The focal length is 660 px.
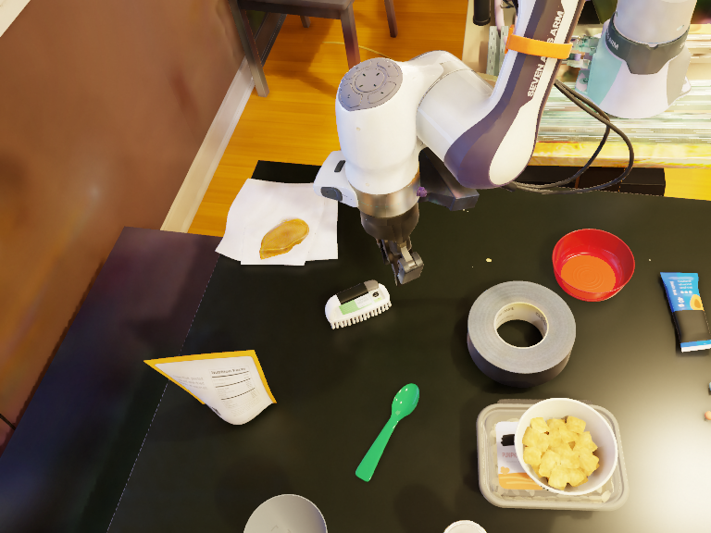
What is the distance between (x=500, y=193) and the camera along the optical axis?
3.821ft

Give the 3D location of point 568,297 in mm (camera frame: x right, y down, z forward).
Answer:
(336, 49, 1031)

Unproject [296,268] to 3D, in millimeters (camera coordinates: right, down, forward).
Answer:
(-101, 4, 1128)

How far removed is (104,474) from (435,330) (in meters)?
0.729

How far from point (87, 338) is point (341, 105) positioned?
1021 mm

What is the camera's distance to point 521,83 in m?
0.637

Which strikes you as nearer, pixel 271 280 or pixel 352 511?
pixel 352 511

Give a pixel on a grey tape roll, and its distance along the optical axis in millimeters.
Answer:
[555, 357], 923 millimeters

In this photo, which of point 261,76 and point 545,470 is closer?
point 545,470

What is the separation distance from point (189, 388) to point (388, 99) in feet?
1.598

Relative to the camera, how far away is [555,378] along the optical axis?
958 mm

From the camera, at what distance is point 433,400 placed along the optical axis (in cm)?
96.3

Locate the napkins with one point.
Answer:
(270, 198)

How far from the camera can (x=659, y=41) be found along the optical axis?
0.995 meters

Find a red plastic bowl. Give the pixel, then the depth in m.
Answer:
(603,255), 1.060 m

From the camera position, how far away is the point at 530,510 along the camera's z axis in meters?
0.861

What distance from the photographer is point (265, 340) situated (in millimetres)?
1056

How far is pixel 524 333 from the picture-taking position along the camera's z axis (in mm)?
1005

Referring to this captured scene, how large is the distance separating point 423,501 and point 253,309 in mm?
415

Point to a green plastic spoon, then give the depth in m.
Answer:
(407, 394), 0.968 m

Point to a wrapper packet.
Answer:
(690,315)

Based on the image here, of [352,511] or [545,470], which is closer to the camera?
[545,470]
